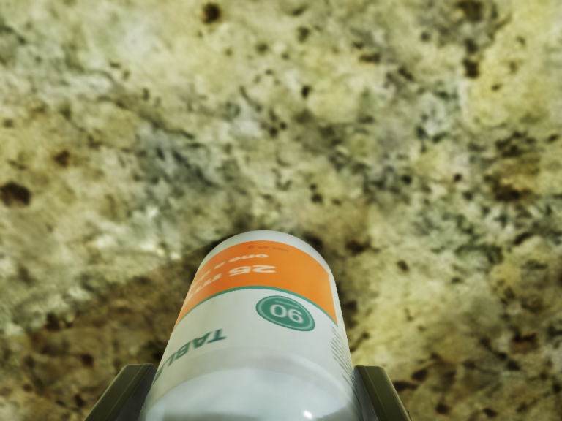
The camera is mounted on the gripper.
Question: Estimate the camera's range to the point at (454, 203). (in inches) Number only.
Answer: 6.8

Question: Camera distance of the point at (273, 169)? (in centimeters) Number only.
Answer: 17.0

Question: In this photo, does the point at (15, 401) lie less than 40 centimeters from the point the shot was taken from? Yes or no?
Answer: Yes

